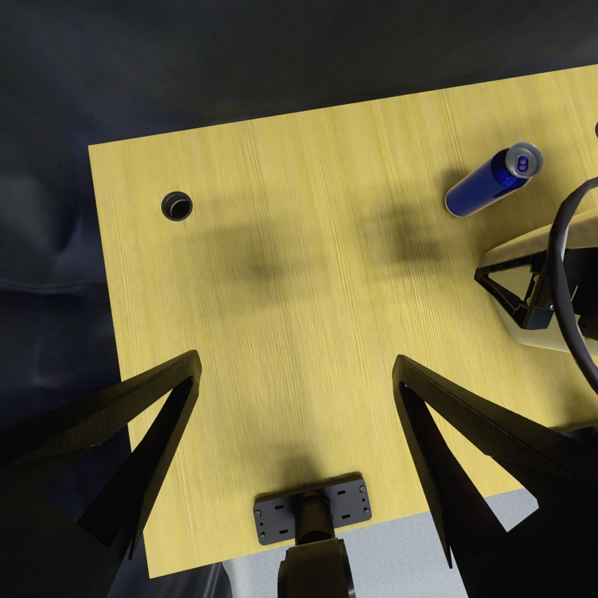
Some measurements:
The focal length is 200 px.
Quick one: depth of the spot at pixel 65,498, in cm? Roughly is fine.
Close to 39 cm.

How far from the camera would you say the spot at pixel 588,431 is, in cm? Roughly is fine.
Close to 36 cm.

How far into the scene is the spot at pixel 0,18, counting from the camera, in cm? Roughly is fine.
It's about 22 cm away.

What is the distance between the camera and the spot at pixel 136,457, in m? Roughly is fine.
Roughly 0.07 m from the viewpoint.

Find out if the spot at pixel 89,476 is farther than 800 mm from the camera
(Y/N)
N

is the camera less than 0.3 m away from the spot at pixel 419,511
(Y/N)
N

